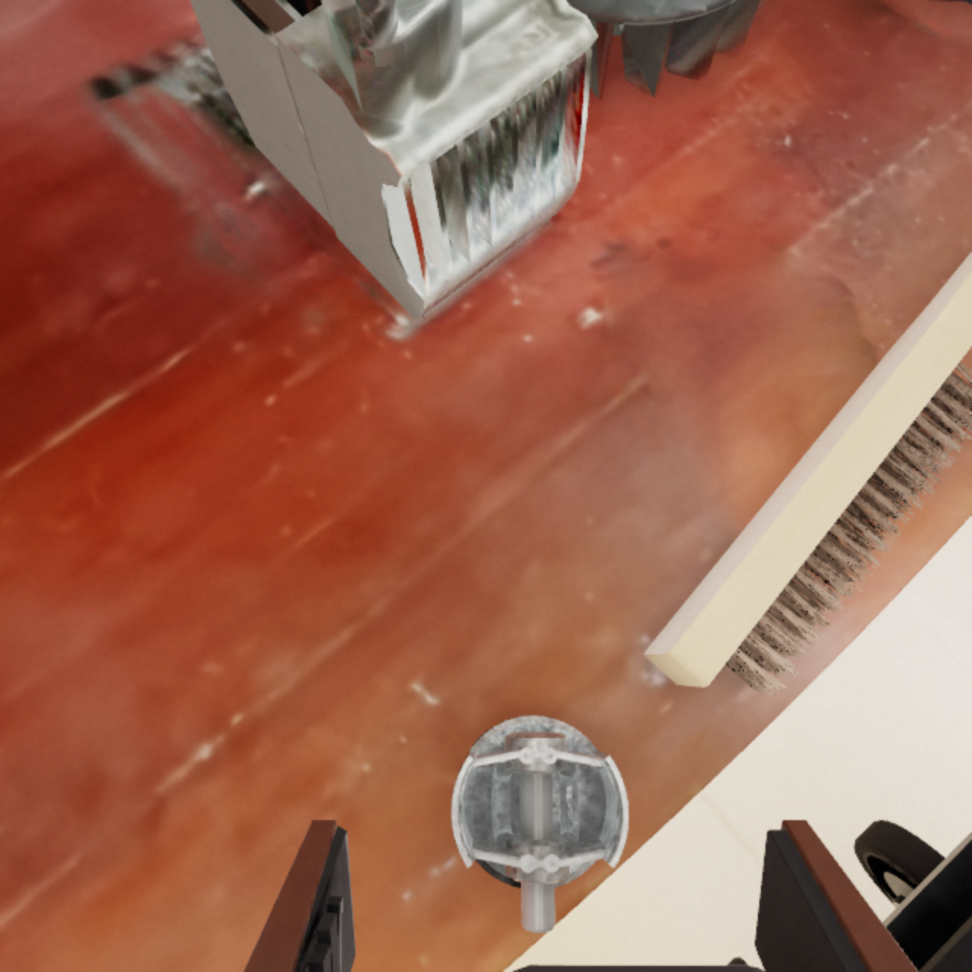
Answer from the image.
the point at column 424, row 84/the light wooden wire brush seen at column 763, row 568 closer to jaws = light wooden wire brush seen at column 763, row 568
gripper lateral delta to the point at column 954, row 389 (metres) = 0.160 right
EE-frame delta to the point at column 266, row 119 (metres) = 0.092 left; 0.166 up; 0.176 forward
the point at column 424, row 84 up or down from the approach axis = up
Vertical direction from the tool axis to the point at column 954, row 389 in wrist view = up
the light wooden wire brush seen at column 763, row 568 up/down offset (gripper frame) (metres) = 0.020 up
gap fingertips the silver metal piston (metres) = 0.087
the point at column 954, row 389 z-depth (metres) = 0.266
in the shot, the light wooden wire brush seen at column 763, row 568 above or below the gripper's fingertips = above
